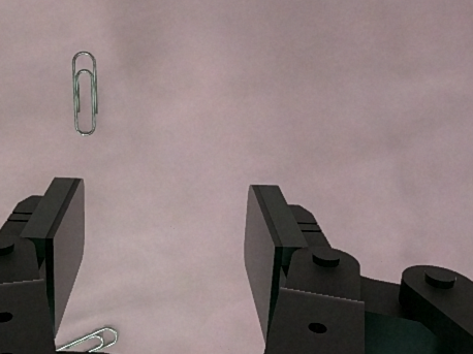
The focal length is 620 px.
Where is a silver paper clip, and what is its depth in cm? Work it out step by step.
Pixel: (75, 77)
Opposite edges: (83, 51), (86, 136)
Size in the image = √((86 − 83)² + (136 − 51)²) = 85 px
Actual size ≈ 2.8 cm
Depth = focal length × actual size / size in the image = 620 × 2.8 / 85 = 20.4 cm
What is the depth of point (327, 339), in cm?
8.0
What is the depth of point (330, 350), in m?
0.08
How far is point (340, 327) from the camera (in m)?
0.08
